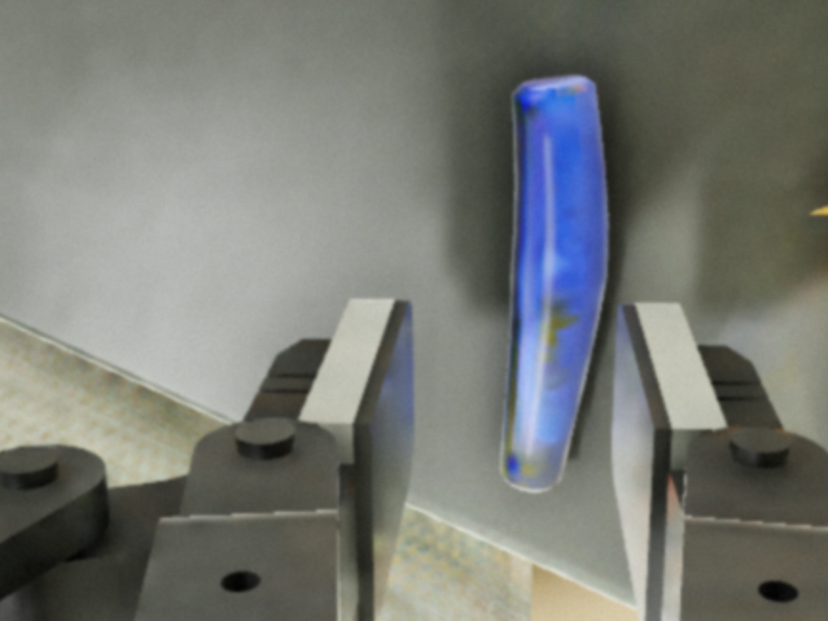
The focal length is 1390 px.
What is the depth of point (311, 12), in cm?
17.3
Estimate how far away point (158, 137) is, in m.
0.179
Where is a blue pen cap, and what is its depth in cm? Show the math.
Location: (554, 158)
Endpoints: (511, 281), (605, 284)
Size in pixels = √((605 − 511)² + (284 − 281)²) = 94 px
True size ≈ 1.2 cm
Depth = focal length × true size ÷ size in pixels = 1390 × 1.2 ÷ 94 = 17.7 cm
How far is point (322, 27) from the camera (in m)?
0.173
